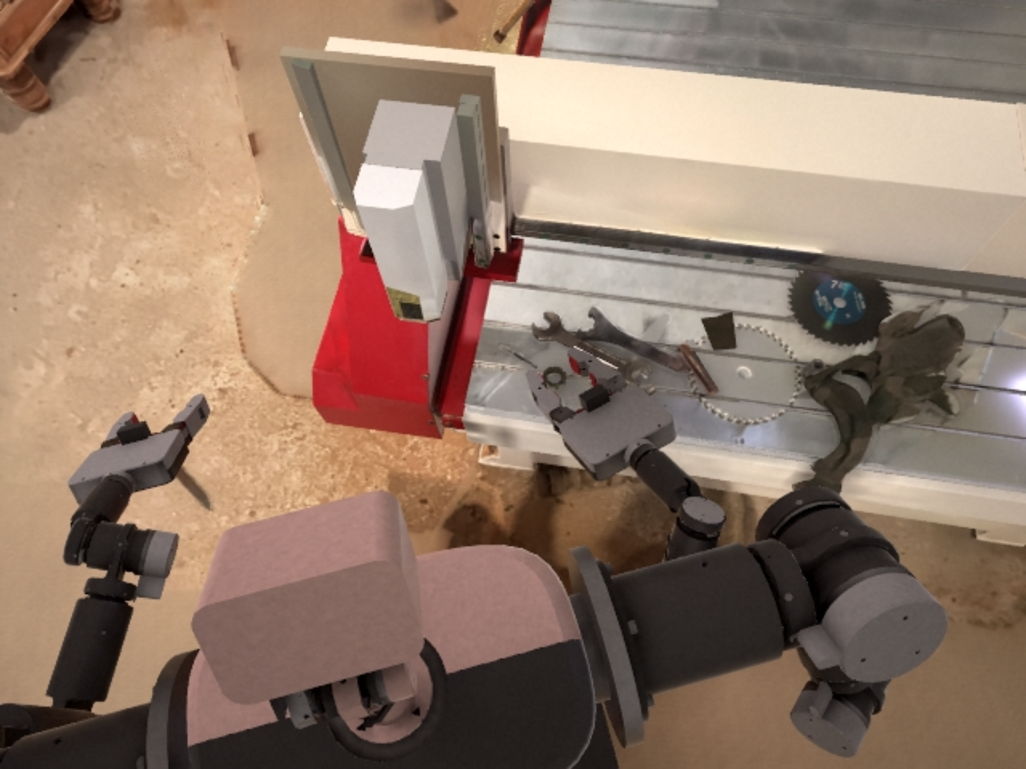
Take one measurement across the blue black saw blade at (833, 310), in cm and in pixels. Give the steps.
Real size: about 17.5 cm
Opposite edges: (790, 305), (887, 317)
Apparent size = sqrt((887 - 790)^2 + (317 - 305)^2) = 98 px
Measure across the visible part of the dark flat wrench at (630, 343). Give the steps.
Real size: about 19.3 cm
Opposite edges: (593, 325), (689, 373)
Apparent size = sqrt((689 - 593)^2 + (373 - 325)^2) = 107 px
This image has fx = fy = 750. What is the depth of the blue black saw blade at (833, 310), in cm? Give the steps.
Depth = focal length * real size / apparent size = 750 * 17.5 / 98 = 133.9 cm
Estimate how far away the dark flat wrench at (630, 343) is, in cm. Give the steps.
Depth = focal length * real size / apparent size = 750 * 19.3 / 107 = 135.3 cm
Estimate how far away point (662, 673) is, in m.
0.603
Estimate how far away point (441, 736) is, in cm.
52.9
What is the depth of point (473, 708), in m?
0.535
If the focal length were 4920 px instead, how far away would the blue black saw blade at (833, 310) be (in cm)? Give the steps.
Depth = focal length * real size / apparent size = 4920 * 17.5 / 98 = 878.6 cm
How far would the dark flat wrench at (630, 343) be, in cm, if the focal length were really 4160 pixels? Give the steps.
Depth = focal length * real size / apparent size = 4160 * 19.3 / 107 = 750.4 cm
